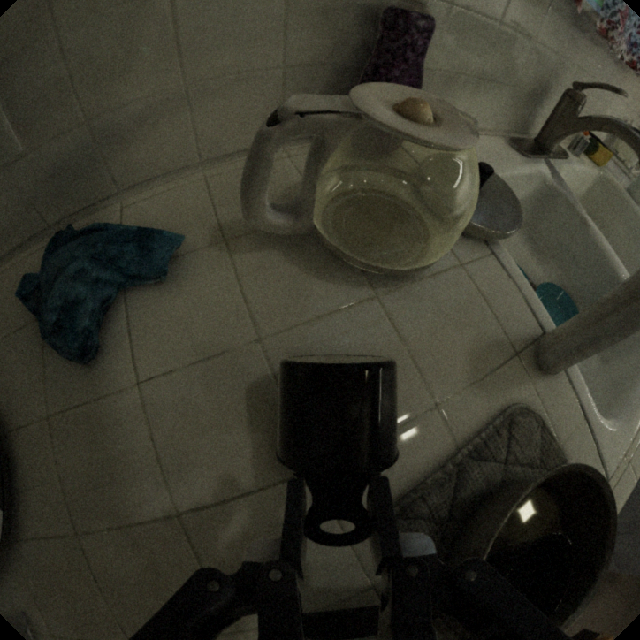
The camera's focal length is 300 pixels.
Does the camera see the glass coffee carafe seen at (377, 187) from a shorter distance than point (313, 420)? no
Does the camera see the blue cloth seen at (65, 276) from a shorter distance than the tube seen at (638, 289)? no
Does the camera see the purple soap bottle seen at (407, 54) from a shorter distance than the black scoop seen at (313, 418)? no
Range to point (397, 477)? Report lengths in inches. Around 8.0 in.
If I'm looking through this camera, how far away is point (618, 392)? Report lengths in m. I'd say 0.300 m.
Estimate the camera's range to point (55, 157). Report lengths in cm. Around 20.6 cm.
